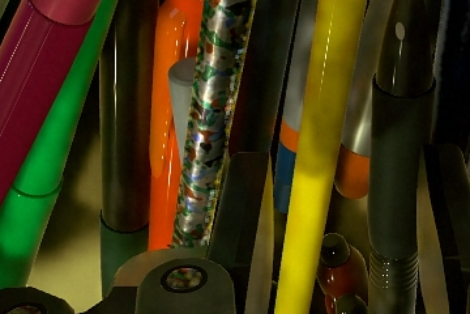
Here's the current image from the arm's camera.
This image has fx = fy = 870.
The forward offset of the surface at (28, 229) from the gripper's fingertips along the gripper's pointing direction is 0.6 inches.
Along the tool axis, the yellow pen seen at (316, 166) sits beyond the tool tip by 0.3 inches.
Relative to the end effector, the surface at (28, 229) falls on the left.
